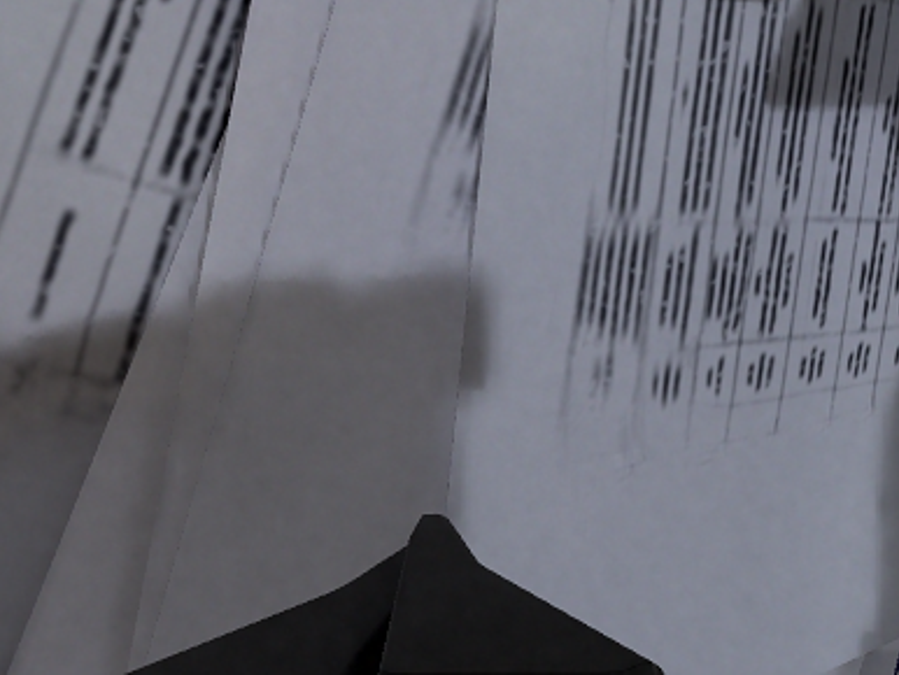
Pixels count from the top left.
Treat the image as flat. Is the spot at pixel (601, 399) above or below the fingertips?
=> Above.
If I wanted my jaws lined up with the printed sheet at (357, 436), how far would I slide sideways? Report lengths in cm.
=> left 1.4
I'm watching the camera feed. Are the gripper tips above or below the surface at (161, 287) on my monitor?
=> Below.
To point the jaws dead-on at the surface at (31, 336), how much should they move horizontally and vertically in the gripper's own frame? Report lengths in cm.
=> left 5.1; up 2.8
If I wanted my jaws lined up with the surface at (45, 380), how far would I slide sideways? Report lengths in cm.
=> left 5.1
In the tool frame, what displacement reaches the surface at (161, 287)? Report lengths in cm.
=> left 3.7; up 3.1; forward 2.1
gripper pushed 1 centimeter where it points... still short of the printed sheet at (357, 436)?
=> Yes.
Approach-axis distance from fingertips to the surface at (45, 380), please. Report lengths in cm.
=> 1.1
